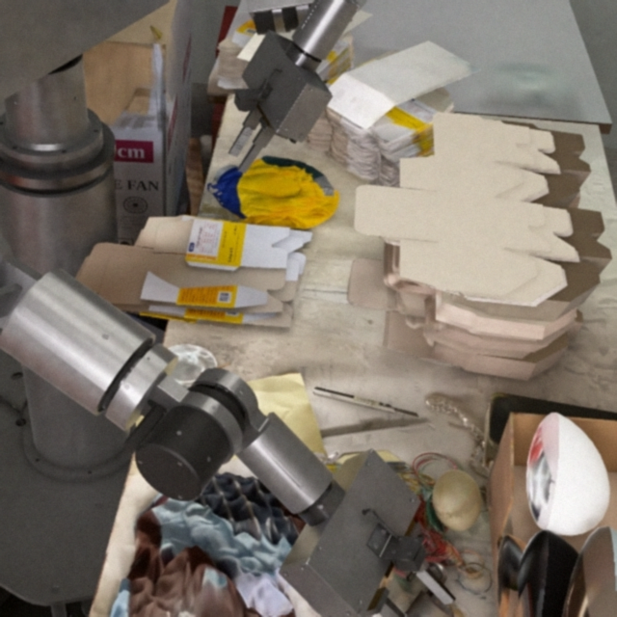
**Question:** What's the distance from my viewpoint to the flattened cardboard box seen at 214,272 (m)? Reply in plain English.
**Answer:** The camera is separated from the flattened cardboard box seen at 214,272 by 1.31 meters.

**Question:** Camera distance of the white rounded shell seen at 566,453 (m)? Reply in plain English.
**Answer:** In this image, the depth of the white rounded shell seen at 566,453 is roughly 0.93 meters.

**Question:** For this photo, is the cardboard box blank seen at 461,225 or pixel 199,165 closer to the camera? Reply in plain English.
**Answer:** Looking at the cardboard box blank seen at 461,225 and pixel 199,165, what sits nearer the lens is the cardboard box blank seen at 461,225.

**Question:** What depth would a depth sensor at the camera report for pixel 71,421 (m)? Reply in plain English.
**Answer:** Along the camera's viewing axis, pixel 71,421 is 1.55 meters out.

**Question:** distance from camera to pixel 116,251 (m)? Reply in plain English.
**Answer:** The camera is separated from pixel 116,251 by 1.33 meters.

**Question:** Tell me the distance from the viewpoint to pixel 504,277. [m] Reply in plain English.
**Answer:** Judging by eye, pixel 504,277 is 1.14 meters from the camera.

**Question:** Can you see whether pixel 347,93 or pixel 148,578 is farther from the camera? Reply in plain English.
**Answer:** Of the two, pixel 347,93 and pixel 148,578, the farther is pixel 347,93.

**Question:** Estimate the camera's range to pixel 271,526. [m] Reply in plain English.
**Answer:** The camera is separated from pixel 271,526 by 1.02 meters.

